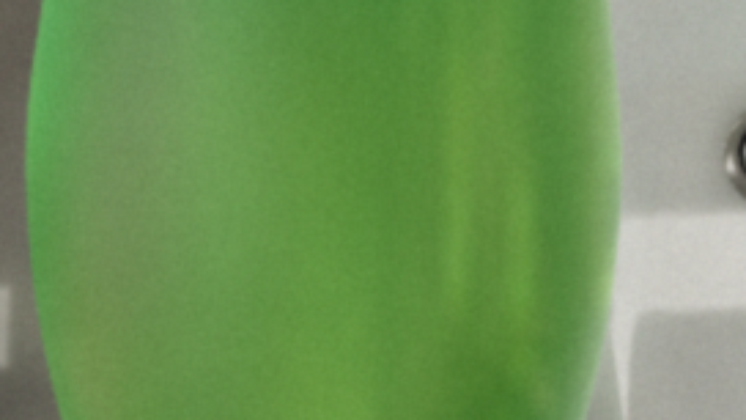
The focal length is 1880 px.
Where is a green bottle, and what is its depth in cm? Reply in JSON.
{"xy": [355, 300], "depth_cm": 10.6}
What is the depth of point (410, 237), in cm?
10.5
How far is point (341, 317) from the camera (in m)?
0.106
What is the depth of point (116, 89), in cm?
10.7
